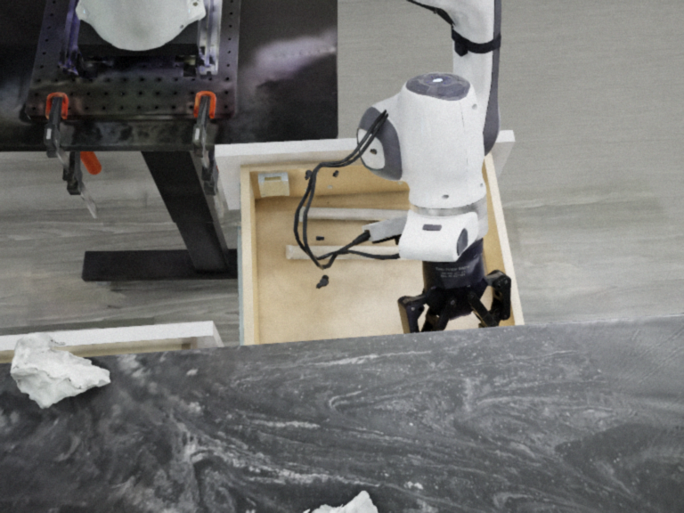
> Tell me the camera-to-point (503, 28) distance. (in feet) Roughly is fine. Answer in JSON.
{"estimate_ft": 7}
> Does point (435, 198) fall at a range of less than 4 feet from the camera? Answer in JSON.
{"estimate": true}
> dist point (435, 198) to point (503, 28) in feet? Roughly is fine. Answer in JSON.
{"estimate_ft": 5}
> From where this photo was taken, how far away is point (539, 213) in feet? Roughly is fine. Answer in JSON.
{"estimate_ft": 6}
